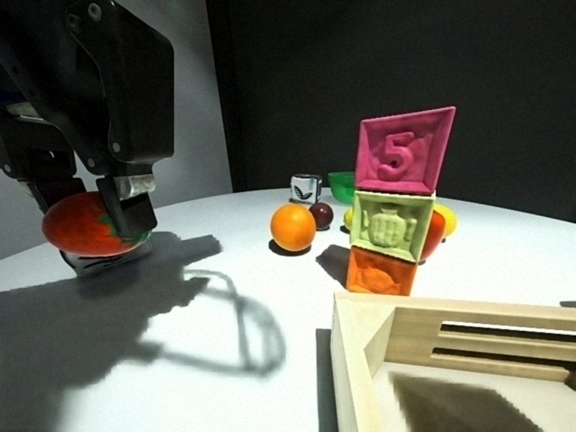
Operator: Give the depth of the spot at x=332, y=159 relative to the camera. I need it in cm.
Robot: 87.7 cm
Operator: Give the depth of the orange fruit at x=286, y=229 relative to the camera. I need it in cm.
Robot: 22.2 cm
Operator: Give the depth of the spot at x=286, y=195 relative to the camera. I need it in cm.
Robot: 63.8 cm
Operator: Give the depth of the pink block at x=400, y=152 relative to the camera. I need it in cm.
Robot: 12.0 cm
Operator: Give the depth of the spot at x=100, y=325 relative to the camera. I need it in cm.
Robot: 14.9 cm
